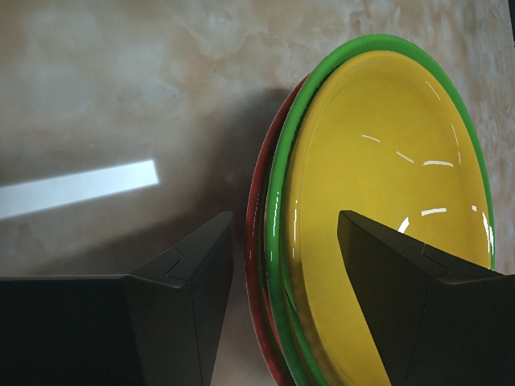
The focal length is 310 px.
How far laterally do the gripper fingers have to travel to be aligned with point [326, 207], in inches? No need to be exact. Right by 1in.
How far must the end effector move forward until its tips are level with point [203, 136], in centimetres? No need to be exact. 5cm.
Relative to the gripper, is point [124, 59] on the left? Yes.
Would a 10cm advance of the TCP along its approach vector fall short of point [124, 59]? No.
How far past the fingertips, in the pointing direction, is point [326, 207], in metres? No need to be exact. 0.04m.
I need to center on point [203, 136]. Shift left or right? Left.
